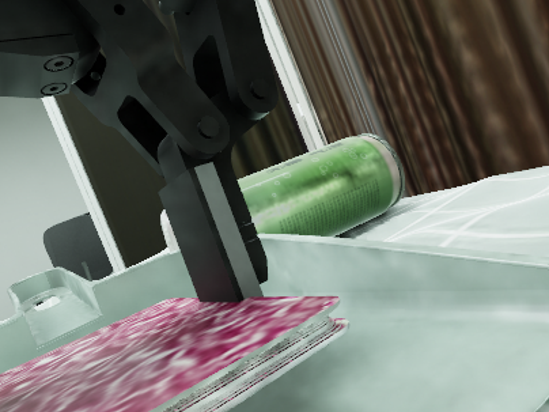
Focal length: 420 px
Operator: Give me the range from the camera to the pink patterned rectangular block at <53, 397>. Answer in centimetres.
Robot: roughly 6.8 centimetres
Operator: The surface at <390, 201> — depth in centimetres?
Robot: roughly 27.4 centimetres
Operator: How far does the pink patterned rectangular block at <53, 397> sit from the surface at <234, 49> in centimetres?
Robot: roughly 8.6 centimetres
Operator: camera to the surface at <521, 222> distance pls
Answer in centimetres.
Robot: roughly 15.7 centimetres
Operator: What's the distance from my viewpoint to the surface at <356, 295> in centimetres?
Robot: roughly 11.9 centimetres
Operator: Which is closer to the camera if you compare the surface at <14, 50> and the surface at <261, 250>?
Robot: the surface at <14, 50>
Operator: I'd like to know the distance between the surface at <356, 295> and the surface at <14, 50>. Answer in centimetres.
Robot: roughly 10.1 centimetres
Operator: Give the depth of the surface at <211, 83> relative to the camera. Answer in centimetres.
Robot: roughly 12.3 centimetres
